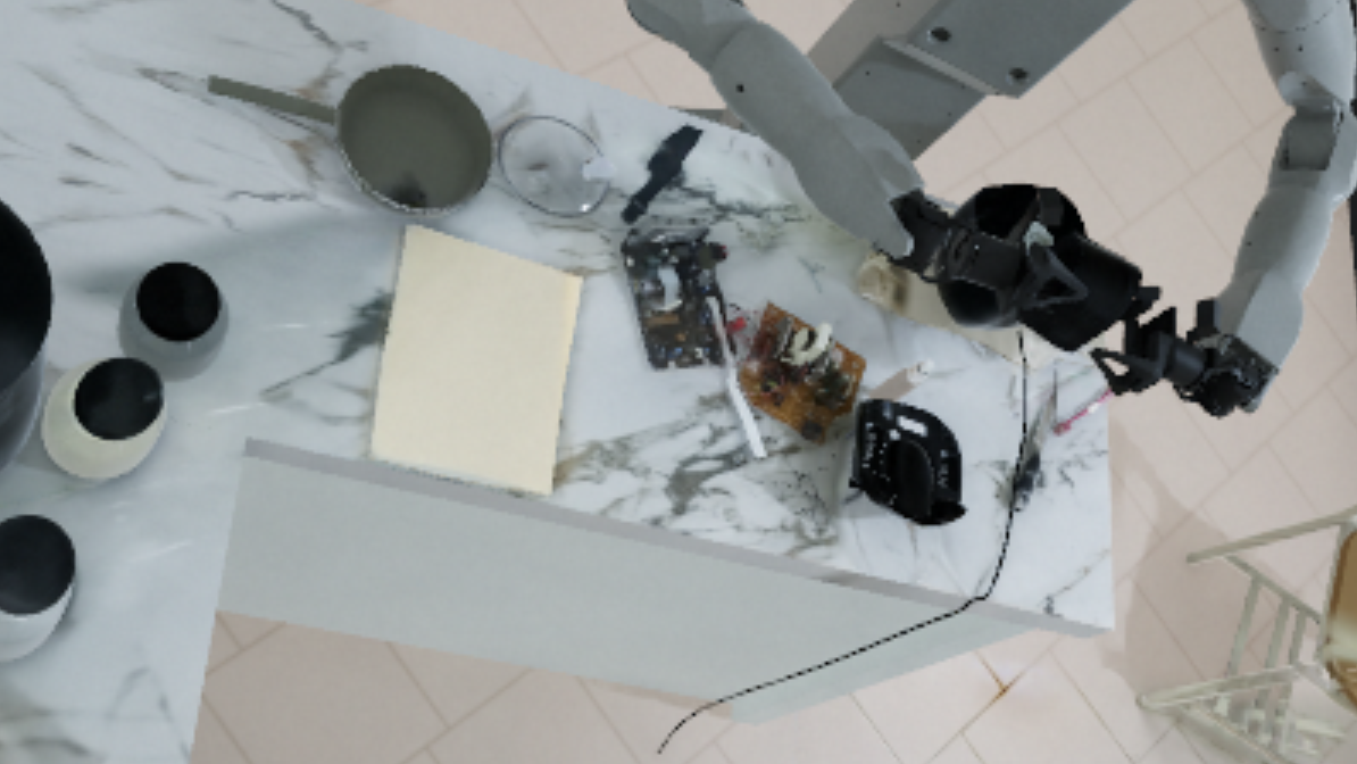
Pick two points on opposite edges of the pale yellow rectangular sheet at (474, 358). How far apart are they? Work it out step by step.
True size ≈ 22.6 cm
Opposite edges: (385, 344), (565, 374)
Size in the image = √((565 − 385)² + (374 − 344)²) = 182 px
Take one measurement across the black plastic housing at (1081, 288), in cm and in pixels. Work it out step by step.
True size ≈ 13.8 cm
Opposite edges: (1051, 344), (1104, 248)
Size in the image = √((1104 − 1051)² + (344 − 248)²) = 110 px
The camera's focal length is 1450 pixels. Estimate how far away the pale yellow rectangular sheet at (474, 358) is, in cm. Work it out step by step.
Depth = focal length × true size / size in the image = 1450 × 22.6 / 182 = 180.1 cm
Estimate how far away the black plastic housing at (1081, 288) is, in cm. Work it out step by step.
Depth = focal length × true size / size in the image = 1450 × 13.8 / 110 = 181.9 cm
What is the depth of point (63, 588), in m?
1.41
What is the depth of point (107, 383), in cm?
149.0
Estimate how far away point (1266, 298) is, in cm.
189.3
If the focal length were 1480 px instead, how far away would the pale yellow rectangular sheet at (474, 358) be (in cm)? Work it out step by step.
Depth = focal length × true size / size in the image = 1480 × 22.6 / 182 = 183.8 cm
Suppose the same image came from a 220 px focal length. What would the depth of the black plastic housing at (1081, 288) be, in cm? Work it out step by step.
Depth = focal length × true size / size in the image = 220 × 13.8 / 110 = 27.6 cm
